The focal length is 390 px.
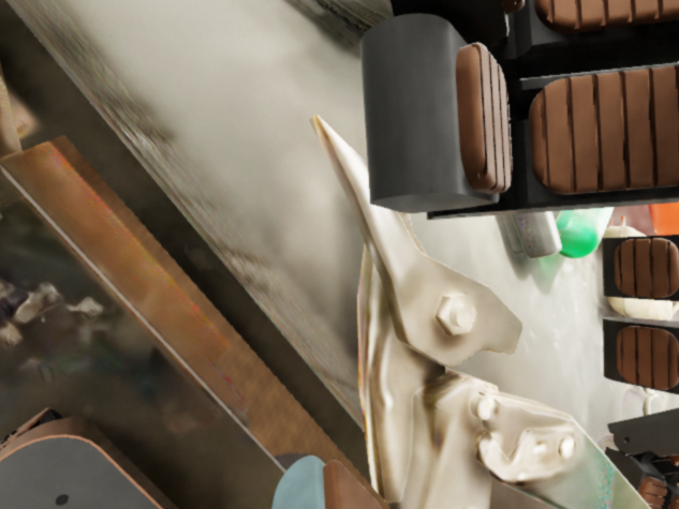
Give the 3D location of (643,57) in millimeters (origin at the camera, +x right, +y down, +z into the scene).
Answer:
(52, -34, 65)

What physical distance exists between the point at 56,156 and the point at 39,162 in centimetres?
2.3

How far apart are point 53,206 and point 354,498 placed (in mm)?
681

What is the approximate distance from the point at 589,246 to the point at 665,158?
130mm

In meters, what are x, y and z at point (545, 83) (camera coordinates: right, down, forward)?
(0.033, -0.027, 0.060)

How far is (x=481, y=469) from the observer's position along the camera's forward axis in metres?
0.106

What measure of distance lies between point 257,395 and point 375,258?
0.666m

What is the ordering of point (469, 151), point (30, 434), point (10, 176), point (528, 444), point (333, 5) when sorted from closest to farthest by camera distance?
point (469, 151) → point (528, 444) → point (333, 5) → point (30, 434) → point (10, 176)

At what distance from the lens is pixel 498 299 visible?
11.0cm

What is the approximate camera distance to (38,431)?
1.726 ft

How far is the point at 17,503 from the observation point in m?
0.455

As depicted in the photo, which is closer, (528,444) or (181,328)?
(528,444)

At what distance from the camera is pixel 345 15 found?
0.131m

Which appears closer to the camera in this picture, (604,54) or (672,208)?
(604,54)

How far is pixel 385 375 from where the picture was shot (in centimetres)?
10.7

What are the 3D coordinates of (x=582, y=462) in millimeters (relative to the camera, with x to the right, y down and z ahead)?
(76, 65, 117)

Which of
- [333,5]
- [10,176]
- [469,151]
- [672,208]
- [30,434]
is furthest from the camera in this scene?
[10,176]

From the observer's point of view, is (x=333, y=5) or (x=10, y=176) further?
(x=10, y=176)

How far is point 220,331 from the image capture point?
0.687 meters

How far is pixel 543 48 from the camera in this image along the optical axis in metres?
0.059

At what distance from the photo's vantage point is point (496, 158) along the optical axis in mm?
48

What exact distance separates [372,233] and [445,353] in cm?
3.8

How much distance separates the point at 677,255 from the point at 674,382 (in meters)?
0.036
